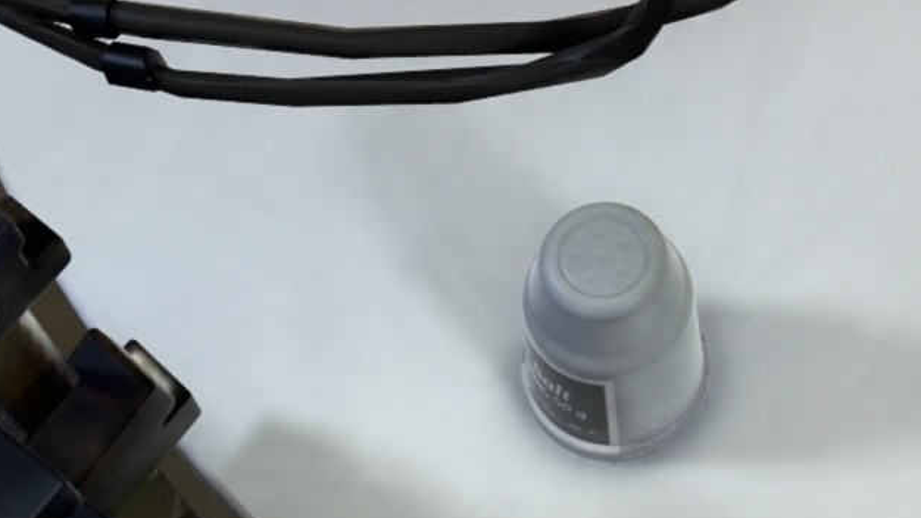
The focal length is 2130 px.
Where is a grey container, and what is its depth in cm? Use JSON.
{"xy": [633, 318], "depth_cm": 45.9}
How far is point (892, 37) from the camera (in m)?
0.548
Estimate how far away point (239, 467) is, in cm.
53.4
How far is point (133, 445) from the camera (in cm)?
46.5
